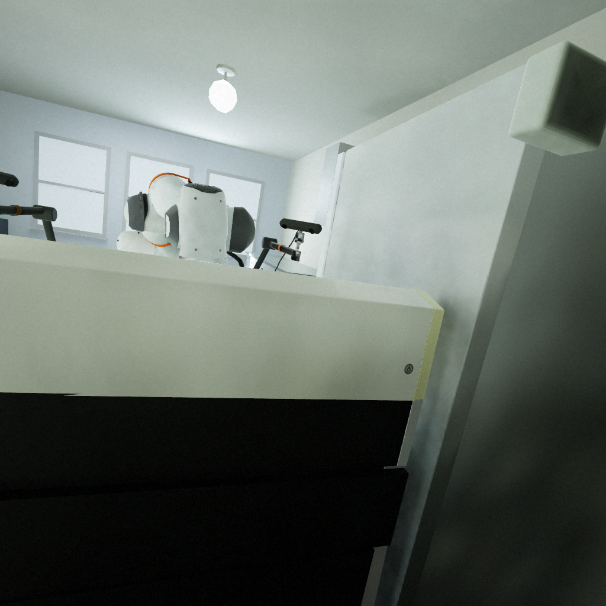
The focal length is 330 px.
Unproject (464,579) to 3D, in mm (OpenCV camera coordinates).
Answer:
(317, 540, 651)

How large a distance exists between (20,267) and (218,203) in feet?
1.012

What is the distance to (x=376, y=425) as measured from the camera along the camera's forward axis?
54.0cm

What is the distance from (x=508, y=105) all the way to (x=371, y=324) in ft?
1.254

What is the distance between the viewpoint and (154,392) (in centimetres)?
42.6

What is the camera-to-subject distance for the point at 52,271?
368 millimetres

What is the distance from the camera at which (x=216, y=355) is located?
1.442 ft

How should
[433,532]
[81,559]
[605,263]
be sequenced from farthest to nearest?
[433,532], [605,263], [81,559]

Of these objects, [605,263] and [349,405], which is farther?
[605,263]

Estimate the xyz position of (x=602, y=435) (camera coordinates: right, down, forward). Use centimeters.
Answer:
(59.9, 26.5, 66.6)

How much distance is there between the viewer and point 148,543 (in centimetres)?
45.5

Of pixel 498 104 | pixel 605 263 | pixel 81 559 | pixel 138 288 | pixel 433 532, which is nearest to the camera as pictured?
pixel 138 288

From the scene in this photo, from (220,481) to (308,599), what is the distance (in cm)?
28.5

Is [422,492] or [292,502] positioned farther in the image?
[422,492]

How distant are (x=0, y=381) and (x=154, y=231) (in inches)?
27.30

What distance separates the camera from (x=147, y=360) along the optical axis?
41.6 centimetres

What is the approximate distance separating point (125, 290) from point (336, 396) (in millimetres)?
324

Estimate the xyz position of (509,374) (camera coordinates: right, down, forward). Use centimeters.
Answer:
(34.5, 11.9, 55.5)

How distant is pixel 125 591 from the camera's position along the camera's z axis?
1.496ft

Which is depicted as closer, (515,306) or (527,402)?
(515,306)

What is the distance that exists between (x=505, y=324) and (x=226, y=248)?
539mm

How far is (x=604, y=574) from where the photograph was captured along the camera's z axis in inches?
31.41

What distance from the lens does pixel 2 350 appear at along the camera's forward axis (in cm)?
37.0
